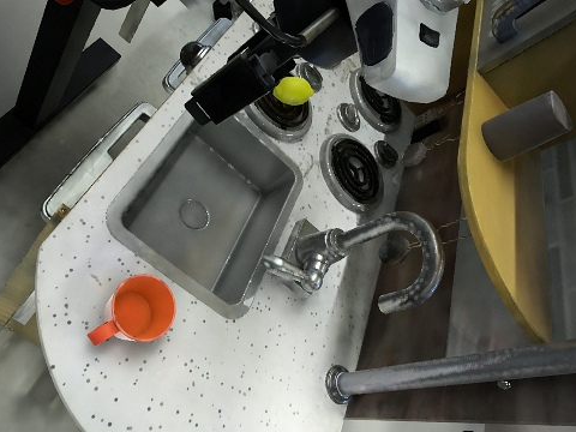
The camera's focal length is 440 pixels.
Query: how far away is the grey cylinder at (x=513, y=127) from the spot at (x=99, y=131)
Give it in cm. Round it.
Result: 94 cm.
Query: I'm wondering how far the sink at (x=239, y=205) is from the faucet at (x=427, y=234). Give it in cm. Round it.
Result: 29 cm.
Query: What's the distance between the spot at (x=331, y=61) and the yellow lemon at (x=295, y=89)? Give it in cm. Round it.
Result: 30 cm.
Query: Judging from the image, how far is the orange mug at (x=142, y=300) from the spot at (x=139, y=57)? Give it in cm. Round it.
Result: 101 cm.
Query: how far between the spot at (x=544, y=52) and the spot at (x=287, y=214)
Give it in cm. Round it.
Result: 33 cm.
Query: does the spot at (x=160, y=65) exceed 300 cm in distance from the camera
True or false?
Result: False.
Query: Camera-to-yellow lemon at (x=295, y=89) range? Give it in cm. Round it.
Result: 61 cm.
